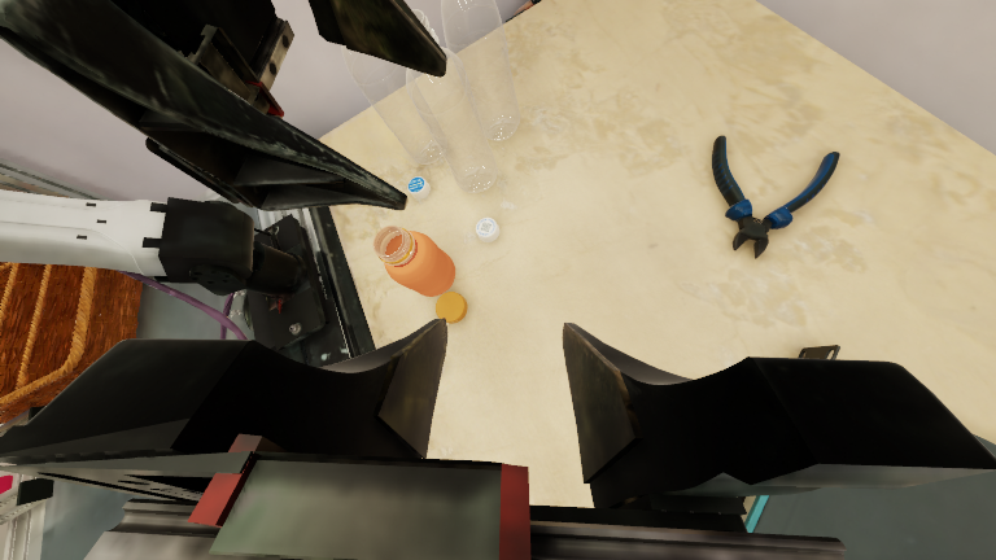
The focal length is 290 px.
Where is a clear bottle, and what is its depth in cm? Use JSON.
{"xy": [454, 126], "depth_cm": 30.1}
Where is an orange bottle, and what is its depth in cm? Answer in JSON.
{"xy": [436, 271], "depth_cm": 33.5}
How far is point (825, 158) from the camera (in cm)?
32.2
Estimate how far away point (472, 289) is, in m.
0.380
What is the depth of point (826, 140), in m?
0.335
